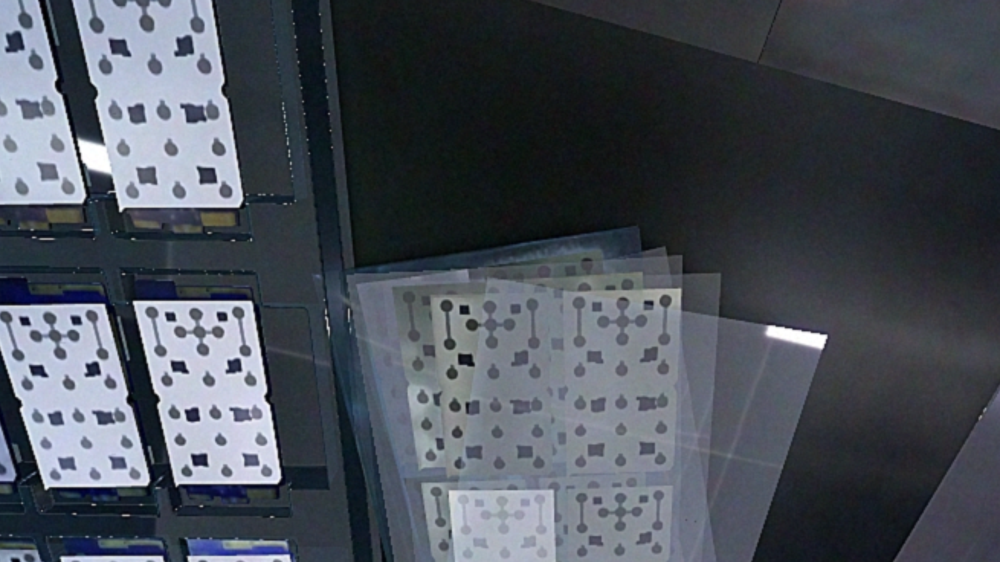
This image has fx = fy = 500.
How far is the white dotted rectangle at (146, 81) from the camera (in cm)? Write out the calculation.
True span ≈ 4.3 cm
Edges: (97, 90), (222, 69)
Span in the image = √((222 − 97)² + (90 − 69)²) = 127 px
Depth = focal length × true span ÷ span in the image = 500 × 4.3 ÷ 127 = 16.9 cm
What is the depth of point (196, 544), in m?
0.21
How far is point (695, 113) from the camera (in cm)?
17.9
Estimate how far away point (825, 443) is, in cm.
21.3
